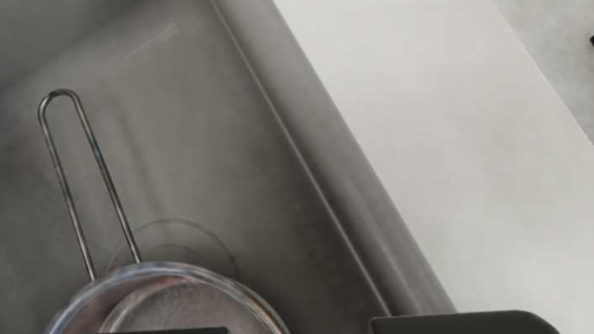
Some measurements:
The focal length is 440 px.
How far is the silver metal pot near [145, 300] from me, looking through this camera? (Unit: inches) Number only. 6.8
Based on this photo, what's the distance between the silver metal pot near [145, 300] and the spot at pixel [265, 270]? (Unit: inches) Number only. 2.0
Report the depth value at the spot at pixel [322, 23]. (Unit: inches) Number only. 4.5
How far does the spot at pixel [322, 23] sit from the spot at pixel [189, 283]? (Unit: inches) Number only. 4.4
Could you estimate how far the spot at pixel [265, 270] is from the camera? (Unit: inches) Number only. 6.6
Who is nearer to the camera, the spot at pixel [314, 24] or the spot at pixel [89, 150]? spot at pixel [314, 24]
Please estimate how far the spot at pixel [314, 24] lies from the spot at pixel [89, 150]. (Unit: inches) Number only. 4.8
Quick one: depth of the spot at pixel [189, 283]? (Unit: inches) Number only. 6.8
